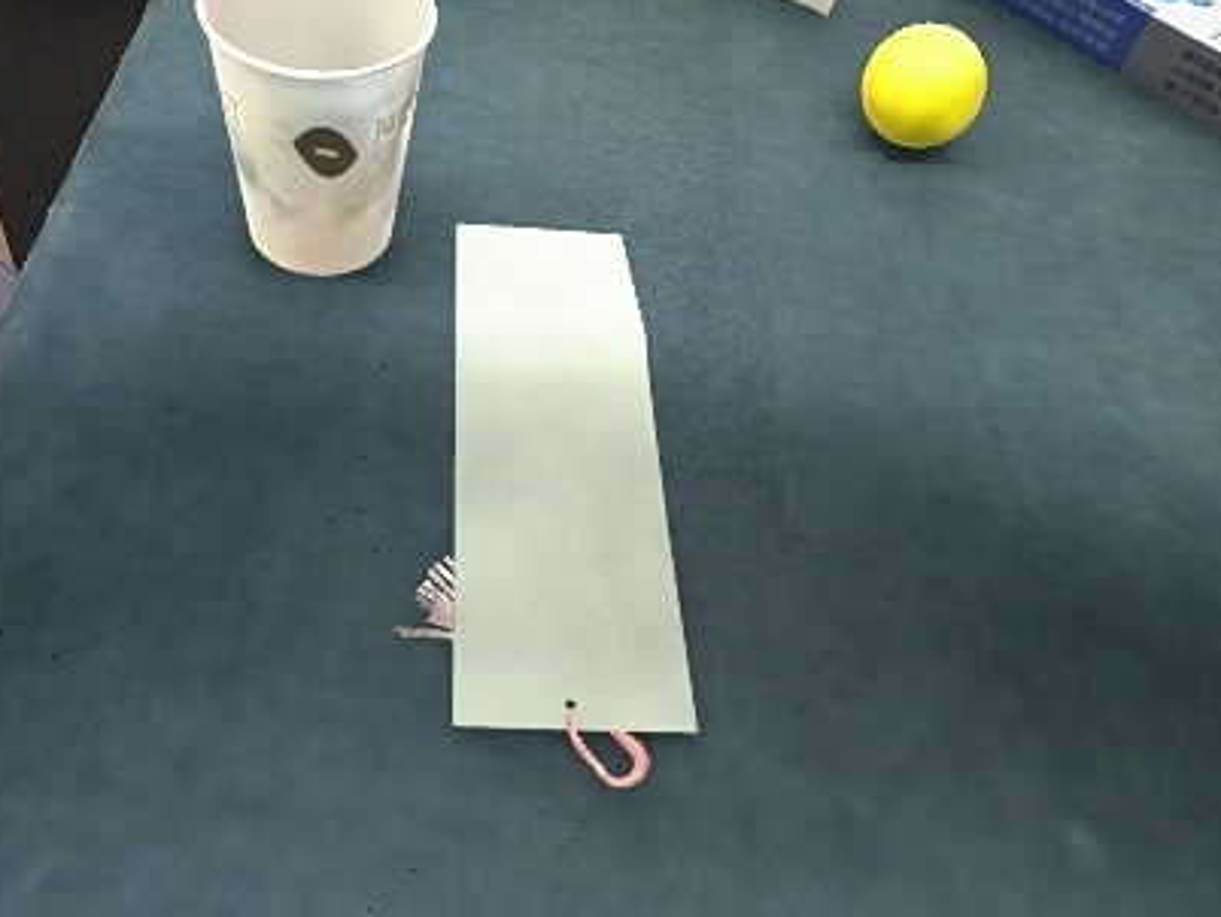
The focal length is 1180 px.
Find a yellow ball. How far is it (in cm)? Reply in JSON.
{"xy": [946, 80], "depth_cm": 48.7}
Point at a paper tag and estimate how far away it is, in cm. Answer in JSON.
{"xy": [578, 517], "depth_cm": 37.8}
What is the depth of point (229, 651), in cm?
33.7
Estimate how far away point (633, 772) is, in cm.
32.6
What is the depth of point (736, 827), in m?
0.323
